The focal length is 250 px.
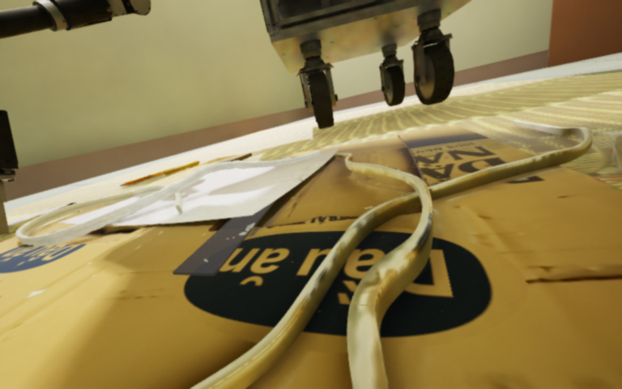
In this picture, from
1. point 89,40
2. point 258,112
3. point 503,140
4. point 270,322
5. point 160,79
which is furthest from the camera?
point 258,112

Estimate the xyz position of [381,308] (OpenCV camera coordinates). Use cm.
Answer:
(2.1, 3.4, 7.4)

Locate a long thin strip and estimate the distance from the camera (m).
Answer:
[152, 196], 0.277 m

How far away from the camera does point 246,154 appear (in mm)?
610

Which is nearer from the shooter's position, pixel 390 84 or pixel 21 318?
pixel 21 318

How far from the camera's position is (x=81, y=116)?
3.694 feet

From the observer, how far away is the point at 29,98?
99.7 centimetres

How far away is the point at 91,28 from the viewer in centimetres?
115.1

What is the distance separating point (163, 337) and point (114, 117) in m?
1.517

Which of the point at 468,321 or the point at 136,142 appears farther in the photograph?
the point at 136,142

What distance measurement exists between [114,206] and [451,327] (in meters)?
0.393

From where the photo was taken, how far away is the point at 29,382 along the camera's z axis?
9.0 centimetres

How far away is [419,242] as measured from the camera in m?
0.093

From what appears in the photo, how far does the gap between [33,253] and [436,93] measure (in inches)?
31.12

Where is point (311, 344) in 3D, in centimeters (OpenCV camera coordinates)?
(0.0, 4.8, 8.0)

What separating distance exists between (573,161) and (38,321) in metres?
0.354

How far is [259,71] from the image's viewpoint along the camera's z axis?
201.7 centimetres

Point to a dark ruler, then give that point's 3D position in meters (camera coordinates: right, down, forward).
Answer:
[199,264], at (-0.062, 0.039, 0.138)

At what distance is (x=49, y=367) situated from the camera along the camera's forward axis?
0.310ft
